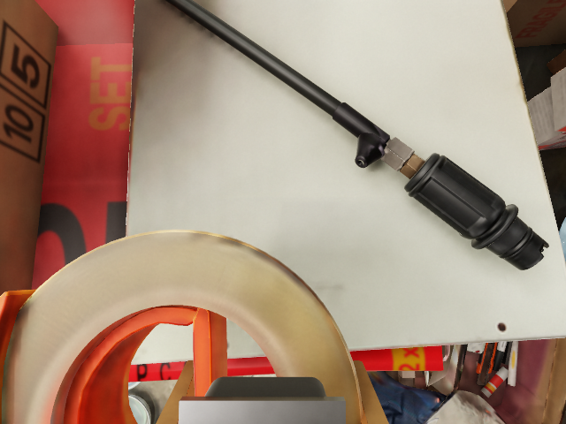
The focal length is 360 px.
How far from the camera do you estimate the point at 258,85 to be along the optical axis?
11.62 inches

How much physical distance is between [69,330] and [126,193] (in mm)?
186

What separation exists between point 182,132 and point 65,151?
0.315ft

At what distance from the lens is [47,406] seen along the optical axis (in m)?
0.114

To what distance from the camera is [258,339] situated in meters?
0.120

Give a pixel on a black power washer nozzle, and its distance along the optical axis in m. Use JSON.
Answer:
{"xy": [453, 200], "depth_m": 0.243}

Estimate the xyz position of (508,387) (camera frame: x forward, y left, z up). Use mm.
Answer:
(771, -481, -375)

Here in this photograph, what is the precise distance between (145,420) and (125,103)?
1142 millimetres

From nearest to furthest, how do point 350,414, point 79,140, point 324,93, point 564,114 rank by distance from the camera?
point 350,414 < point 324,93 < point 79,140 < point 564,114

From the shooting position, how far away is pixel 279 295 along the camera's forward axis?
12.2cm

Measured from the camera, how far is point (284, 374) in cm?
11.8

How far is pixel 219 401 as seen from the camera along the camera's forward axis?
5.9 centimetres

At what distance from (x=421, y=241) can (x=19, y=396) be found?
0.811 feet

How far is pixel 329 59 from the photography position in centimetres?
30.1

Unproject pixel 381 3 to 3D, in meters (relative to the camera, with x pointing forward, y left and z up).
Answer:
(0.312, -0.085, 0.181)

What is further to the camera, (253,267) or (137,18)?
(137,18)

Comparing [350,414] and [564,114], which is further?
[564,114]

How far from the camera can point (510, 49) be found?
30.5 centimetres

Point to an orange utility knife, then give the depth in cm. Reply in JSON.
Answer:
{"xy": [485, 368], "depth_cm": 76.8}
